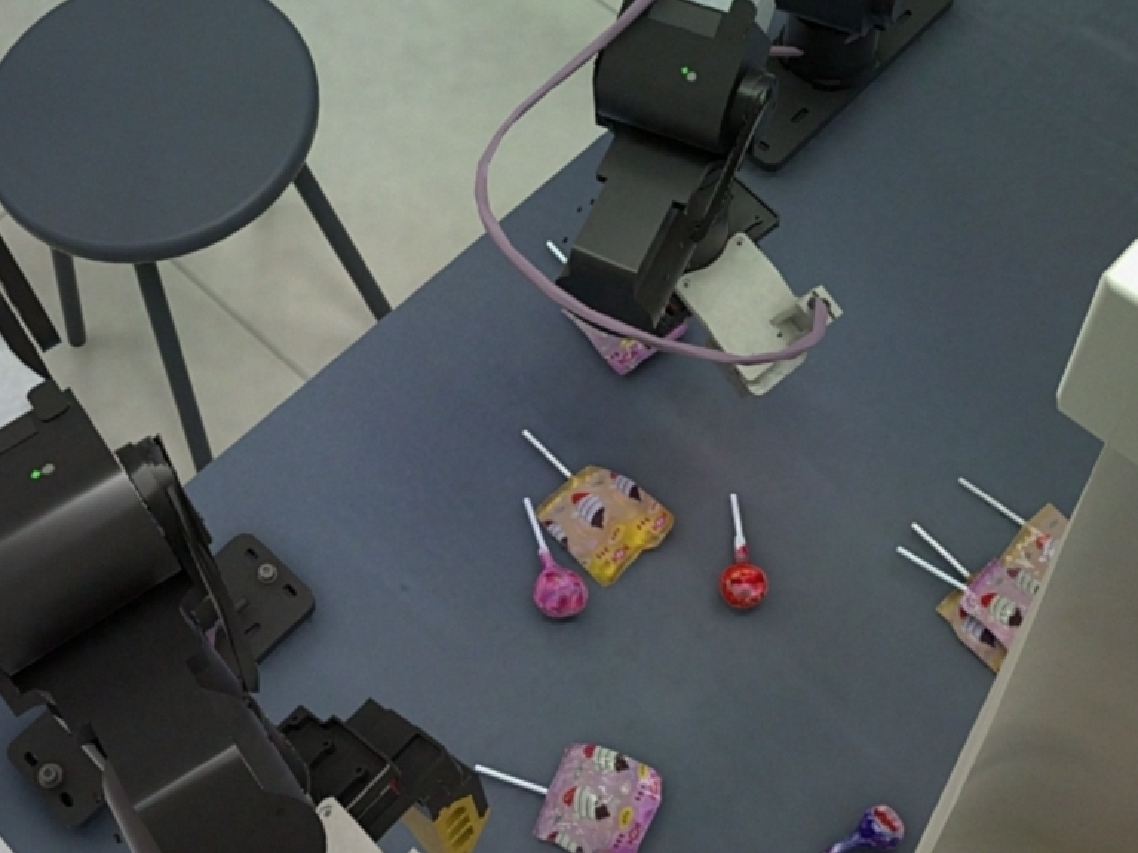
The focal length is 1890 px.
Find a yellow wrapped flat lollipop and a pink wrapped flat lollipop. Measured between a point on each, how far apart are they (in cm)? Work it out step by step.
Yellow wrapped flat lollipop: at (601, 514), depth ≈ 116.9 cm
Pink wrapped flat lollipop: at (603, 806), depth ≈ 108.1 cm
Offset across the image ≈ 15.9 cm
Depth offset = 116.9 - 108.1 = 8.8 cm
Total distance = √(offset across the image² + depth offset²) = √(15.9² + 8.8²) = 18.2 cm
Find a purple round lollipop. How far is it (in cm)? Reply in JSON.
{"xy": [874, 824], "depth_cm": 104.4}
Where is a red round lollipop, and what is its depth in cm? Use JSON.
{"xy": [752, 586], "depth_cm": 111.7}
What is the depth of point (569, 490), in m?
1.183
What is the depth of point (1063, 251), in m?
1.230
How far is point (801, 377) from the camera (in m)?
1.209
